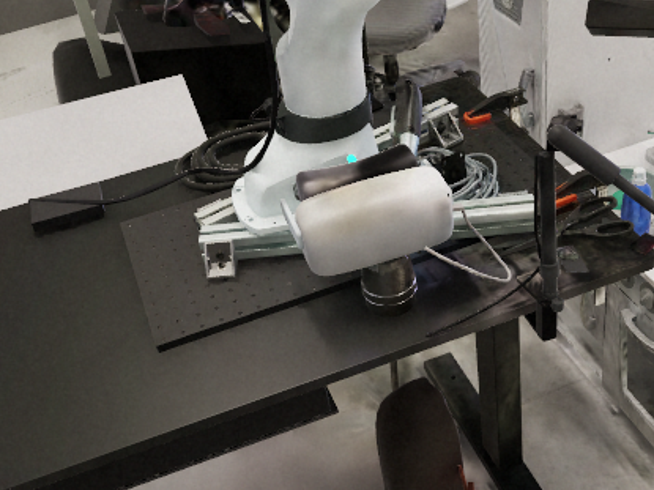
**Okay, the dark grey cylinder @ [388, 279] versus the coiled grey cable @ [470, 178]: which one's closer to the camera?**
It's the dark grey cylinder.

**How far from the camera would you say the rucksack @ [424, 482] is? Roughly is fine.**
I'd say 1.5 m.

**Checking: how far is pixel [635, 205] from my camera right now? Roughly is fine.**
Estimated at 1.5 m.

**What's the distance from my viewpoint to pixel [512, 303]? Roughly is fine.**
It's roughly 1.1 m from the lens.

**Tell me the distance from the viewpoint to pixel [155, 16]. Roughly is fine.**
Pixel [155, 16] sits about 2.8 m away.

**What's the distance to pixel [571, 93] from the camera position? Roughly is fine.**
The depth is 1.7 m.

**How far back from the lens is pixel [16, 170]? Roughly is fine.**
1.7 m.

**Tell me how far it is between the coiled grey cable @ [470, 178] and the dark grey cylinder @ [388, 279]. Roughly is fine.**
Straight line: 0.3 m.

